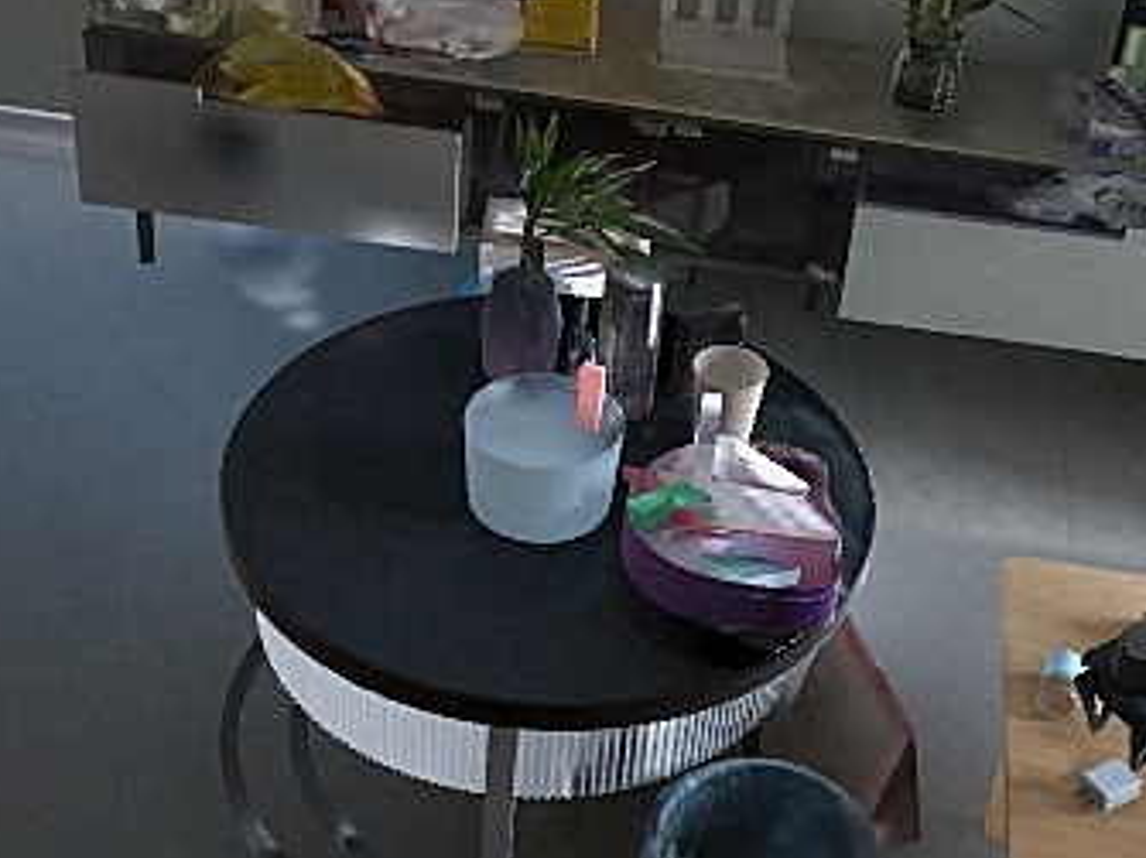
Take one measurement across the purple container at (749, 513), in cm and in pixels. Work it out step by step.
Real span ≈ 23.2 cm
Edge pixels: (626, 508), (837, 518)
Apparent span = √((837 − 626)² + (518 − 508)²) = 211 px
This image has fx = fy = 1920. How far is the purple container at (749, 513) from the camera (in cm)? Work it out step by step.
Distance = focal length × real span ÷ apparent span = 1920 × 23.2 ÷ 211 = 211.1 cm
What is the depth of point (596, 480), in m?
2.036
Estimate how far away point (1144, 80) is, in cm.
308.0
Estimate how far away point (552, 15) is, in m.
2.966
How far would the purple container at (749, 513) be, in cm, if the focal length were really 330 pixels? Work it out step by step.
Distance = focal length × real span ÷ apparent span = 330 × 23.2 ÷ 211 = 36.3 cm
